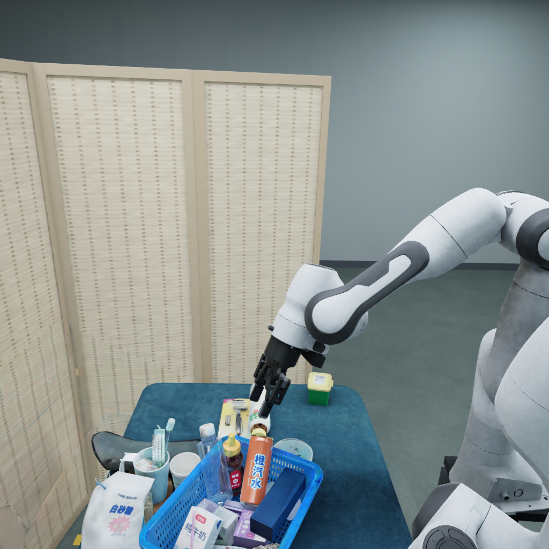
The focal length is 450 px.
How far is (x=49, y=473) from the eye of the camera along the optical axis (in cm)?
167.4

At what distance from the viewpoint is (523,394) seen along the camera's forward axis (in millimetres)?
517

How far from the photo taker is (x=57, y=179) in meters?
1.525

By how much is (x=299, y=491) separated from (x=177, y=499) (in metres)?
0.265

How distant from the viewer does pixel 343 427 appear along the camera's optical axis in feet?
4.337

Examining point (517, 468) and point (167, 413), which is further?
point (167, 413)

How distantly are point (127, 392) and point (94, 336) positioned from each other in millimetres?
283

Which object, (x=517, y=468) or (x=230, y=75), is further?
(x=230, y=75)

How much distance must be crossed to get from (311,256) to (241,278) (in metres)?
0.296

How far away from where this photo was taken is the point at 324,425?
1326 millimetres

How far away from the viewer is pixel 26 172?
1.434 meters

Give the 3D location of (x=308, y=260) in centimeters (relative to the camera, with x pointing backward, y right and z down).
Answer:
(-184.0, 13.9, -5.8)

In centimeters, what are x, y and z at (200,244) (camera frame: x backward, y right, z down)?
(-171.2, -28.1, -11.3)

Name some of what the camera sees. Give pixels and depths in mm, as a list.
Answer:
- blue basket (150, 539): 867 mm
- clear plastic bottle (209, 467): 999 mm
- blue box (290, 490): 986 mm
- orange can (257, 445): 1033 mm
- white carton (200, 528): 895 mm

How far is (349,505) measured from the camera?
1.063m

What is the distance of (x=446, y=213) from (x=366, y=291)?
21.1 cm

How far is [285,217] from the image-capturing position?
175.7 cm

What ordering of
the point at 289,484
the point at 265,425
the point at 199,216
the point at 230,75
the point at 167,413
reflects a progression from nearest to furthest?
the point at 289,484 → the point at 265,425 → the point at 167,413 → the point at 230,75 → the point at 199,216
